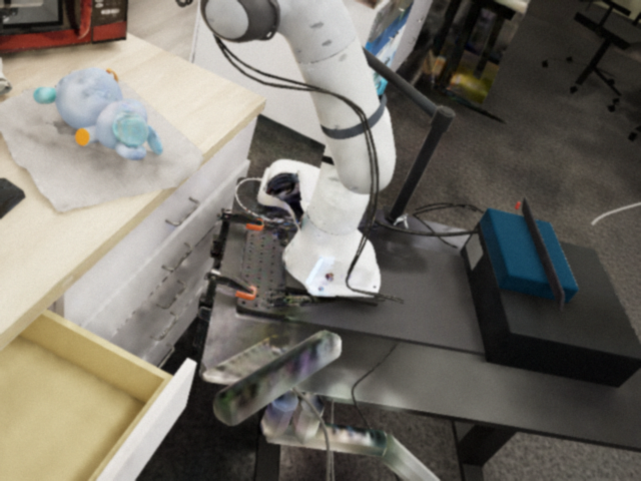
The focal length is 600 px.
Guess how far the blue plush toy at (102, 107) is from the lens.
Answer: About 1.2 meters.
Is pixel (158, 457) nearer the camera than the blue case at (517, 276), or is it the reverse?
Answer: The blue case at (517, 276).
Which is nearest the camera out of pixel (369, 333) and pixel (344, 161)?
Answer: Pixel (344, 161).
